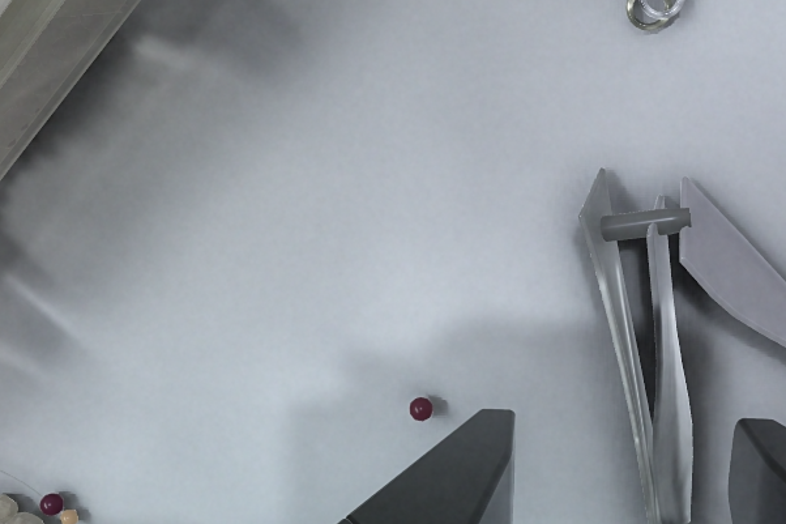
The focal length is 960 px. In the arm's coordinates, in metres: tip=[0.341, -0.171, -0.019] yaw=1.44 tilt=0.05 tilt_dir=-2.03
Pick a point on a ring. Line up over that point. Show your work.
Ring: at (662, 18)
Where the gripper would land: (613, 324)
Offset right in the picture ≈ 0.005 m
Offset up in the picture ≈ 0.047 m
Picture right, in the arm's axes = (cos(yaw), sin(yaw)) = (cos(1.44), sin(1.44)) = (0.130, 0.991)
Picture up, in the arm's axes = (-sin(yaw), cos(yaw)) = (-0.991, 0.130)
Move = offset right · picture right + offset up · picture up = 0.005 · (0.130, 0.991) + 0.047 · (-0.991, 0.130) = (-0.046, 0.011) m
Goal = tip + move = (0.341, -0.171) + (-0.046, 0.011) = (0.295, -0.160) m
Distance to move = √((-0.046)² + 0.011²) = 0.047 m
Lined up before the move (within 0.02 m)? 0.047 ≥ 0.02, so no
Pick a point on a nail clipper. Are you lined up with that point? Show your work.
Nail clipper: at (770, 309)
Where the gripper would land: (613, 324)
Offset right in the picture ≈ 0.023 m
Offset up in the picture ≈ 0.006 m
Picture right, in the arm's axes = (cos(yaw), sin(yaw)) = (cos(1.44), sin(1.44)) = (0.130, 0.991)
Picture up, in the arm's axes = (-sin(yaw), cos(yaw)) = (-0.991, 0.130)
Move = offset right · picture right + offset up · picture up = 0.023 · (0.130, 0.991) + 0.006 · (-0.991, 0.130) = (-0.003, 0.024) m
Goal = tip + move = (0.341, -0.171) + (-0.003, 0.024) = (0.338, -0.147) m
Distance to move = √((-0.003)² + 0.024²) = 0.024 m
Lined up (within 0.02 m)? 0.024 ≥ 0.02, so no
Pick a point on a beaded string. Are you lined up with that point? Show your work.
Beaded string: at (55, 507)
Where the gripper would land: (613, 324)
Offset right in the picture ≈ -0.095 m
Offset up in the picture ≈ -0.039 m
Picture right, in the arm's axes = (cos(yaw), sin(yaw)) = (cos(1.44), sin(1.44)) = (0.130, 0.991)
Picture up, in the arm's axes = (-sin(yaw), cos(yaw)) = (-0.991, 0.130)
Move = offset right · picture right + offset up · picture up = -0.095 · (0.130, 0.991) + (-0.039) · (-0.991, 0.130) = (0.026, -0.099) m
Goal = tip + move = (0.341, -0.171) + (0.026, -0.099) = (0.367, -0.270) m
Distance to move = √(0.026² + (-0.099)²) = 0.102 m
Lined up (within 0.02 m)? 0.102 ≥ 0.02, so no
